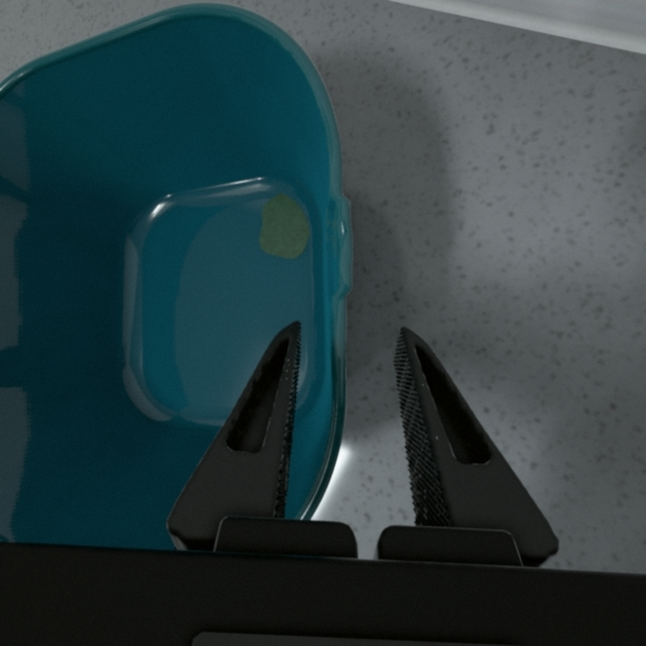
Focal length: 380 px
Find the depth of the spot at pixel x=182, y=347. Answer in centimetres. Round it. Somewhere near 24 centimetres.
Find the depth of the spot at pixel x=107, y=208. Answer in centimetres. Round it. Somewhere near 24 centimetres.
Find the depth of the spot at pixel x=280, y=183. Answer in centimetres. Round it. Somewhere near 22 centimetres.
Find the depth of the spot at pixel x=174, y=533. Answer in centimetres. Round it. Somewhere near 7 centimetres.
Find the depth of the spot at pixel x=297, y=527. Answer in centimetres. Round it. Somewhere near 6 centimetres.
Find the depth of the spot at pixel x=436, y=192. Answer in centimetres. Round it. Somewhere near 20 centimetres.
